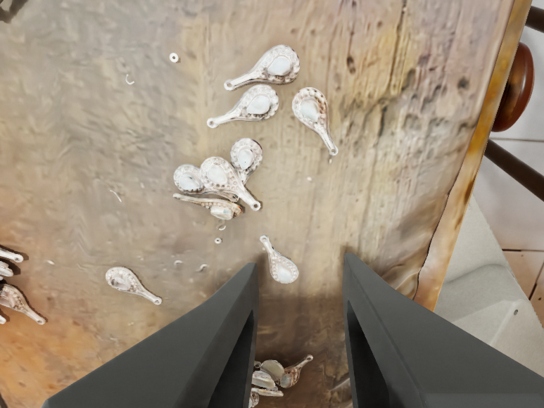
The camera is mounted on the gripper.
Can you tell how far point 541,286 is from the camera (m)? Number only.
1.153
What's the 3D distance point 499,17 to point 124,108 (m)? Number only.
0.111
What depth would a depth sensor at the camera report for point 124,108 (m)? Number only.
0.136
